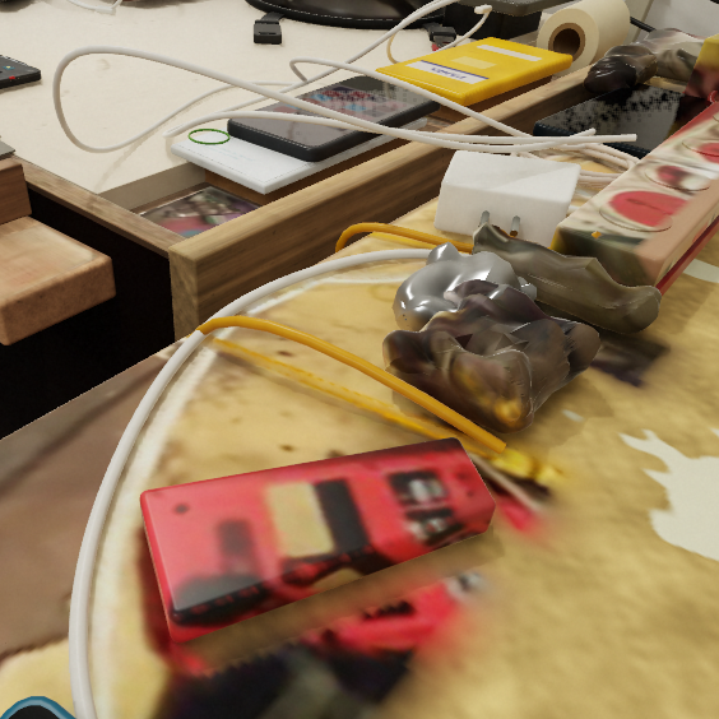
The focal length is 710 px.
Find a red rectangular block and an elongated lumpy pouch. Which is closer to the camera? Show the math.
Red rectangular block: pixel (357, 533), depth ≈ 21.1 cm
Elongated lumpy pouch: pixel (632, 307), depth ≈ 30.7 cm
Depths: 21.1 < 30.7
Closer to the camera: red rectangular block
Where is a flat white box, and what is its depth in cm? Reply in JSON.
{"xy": [265, 177], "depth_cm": 41.9}
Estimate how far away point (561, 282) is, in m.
0.325
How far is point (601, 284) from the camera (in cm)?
31.5
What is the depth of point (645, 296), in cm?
30.7
